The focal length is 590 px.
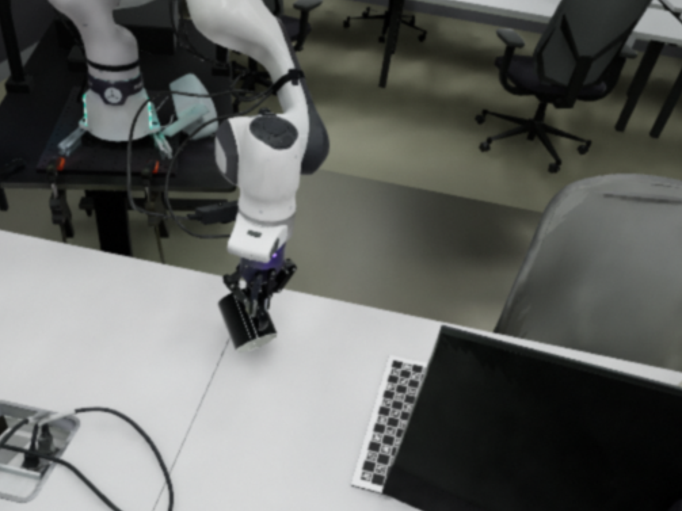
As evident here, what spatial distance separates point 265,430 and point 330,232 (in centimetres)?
179.8

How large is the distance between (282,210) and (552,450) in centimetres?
48.0

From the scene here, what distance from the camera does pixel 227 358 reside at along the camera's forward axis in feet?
3.686

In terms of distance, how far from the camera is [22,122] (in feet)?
4.874

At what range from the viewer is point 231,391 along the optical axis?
3.493ft

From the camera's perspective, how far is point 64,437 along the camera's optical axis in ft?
3.305

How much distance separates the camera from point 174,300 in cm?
122.9

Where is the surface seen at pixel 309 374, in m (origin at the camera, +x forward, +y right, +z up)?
(1.119, -0.060, -0.228)

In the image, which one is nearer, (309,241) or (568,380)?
(568,380)

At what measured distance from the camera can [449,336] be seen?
577 mm

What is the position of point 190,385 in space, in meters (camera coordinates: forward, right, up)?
(1.062, -0.273, -0.236)

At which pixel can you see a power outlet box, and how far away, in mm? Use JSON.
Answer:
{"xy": [8, 480], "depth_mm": 877}

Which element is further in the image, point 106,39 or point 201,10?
point 106,39

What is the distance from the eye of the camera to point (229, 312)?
3.456ft

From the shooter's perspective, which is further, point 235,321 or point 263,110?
point 235,321

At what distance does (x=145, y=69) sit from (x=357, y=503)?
1.479 metres

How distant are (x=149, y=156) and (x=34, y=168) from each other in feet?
0.832

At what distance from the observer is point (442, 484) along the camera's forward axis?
28.54 inches
